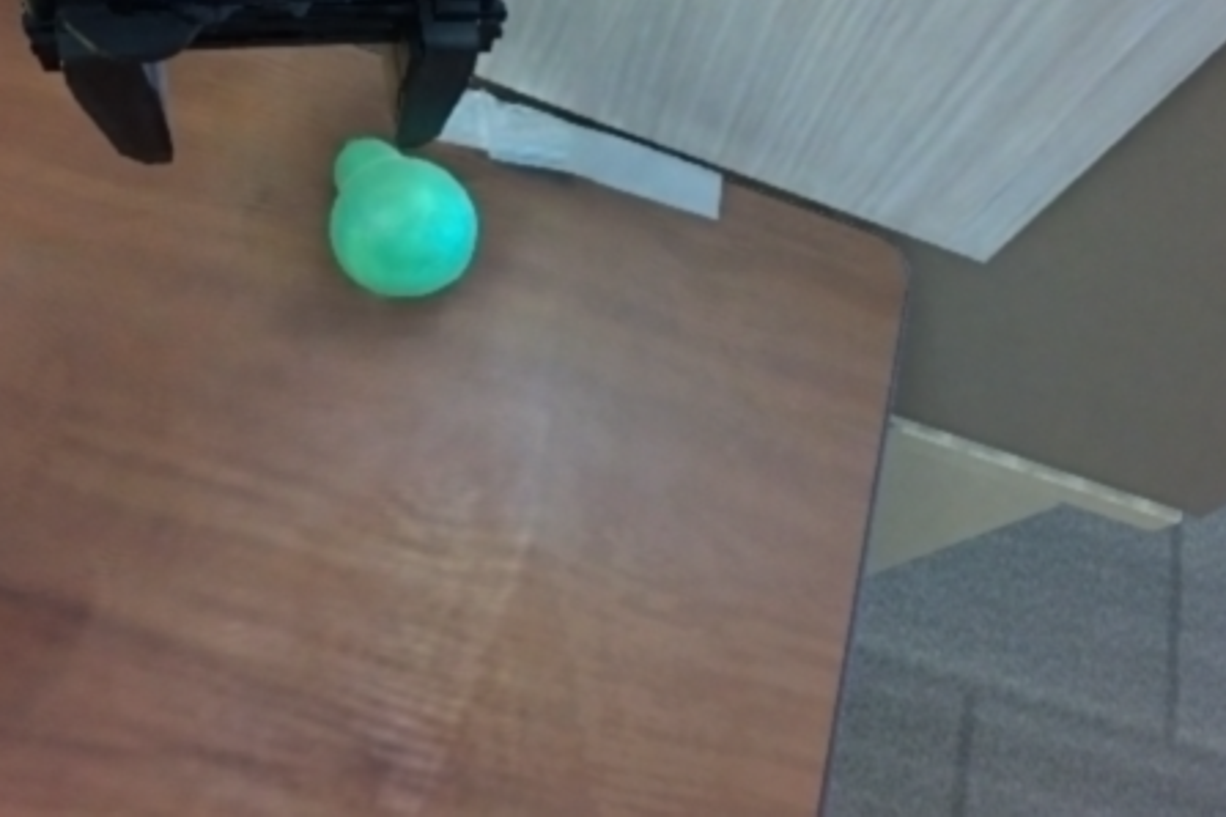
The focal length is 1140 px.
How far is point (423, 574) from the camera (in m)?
0.32
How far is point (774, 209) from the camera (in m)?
0.40
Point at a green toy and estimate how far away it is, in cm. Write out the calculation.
Position in the image: (407, 228)
Opposite edges: (331, 217), (473, 217)
Size in the image = 473 − 331 = 142 px
True size ≈ 3.9 cm
Distance from the camera = focal length × true size / size in the image = 1140 × 3.9 / 142 = 31.3 cm
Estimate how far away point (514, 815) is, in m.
0.30
